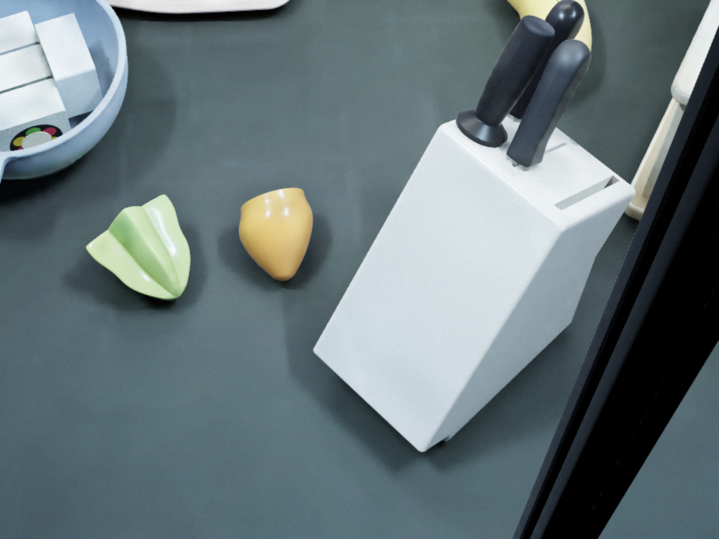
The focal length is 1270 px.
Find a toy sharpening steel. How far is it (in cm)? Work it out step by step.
Pixel: (517, 72)
Endpoints: (474, 142), (537, 17)
Apparent span = √((537 - 474)² + (142 - 17)²) = 140 px
Physical span ≈ 5.6 cm
Distance from the camera = focal length × physical span / apparent span = 1270 × 5.6 / 140 = 50.8 cm
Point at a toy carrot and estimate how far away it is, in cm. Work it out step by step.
Pixel: (286, 229)
Endpoints: (275, 190), (275, 279)
Apparent span = 279 - 190 = 89 px
Physical span ≈ 4.5 cm
Distance from the camera = focal length × physical span / apparent span = 1270 × 4.5 / 89 = 64.2 cm
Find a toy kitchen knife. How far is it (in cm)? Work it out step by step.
Pixel: (548, 106)
Endpoints: (518, 165), (580, 40)
Apparent span = √((580 - 518)² + (165 - 40)²) = 140 px
Physical span ≈ 5.6 cm
Distance from the camera = focal length × physical span / apparent span = 1270 × 5.6 / 140 = 50.8 cm
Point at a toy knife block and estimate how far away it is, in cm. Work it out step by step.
Pixel: (438, 262)
Endpoints: (391, 425), (559, 129)
Apparent span = √((559 - 391)² + (425 - 129)²) = 340 px
Physical span ≈ 15.4 cm
Distance from the camera = focal length × physical span / apparent span = 1270 × 15.4 / 340 = 57.5 cm
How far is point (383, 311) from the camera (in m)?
0.573
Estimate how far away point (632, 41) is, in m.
0.718
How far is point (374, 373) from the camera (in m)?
0.586
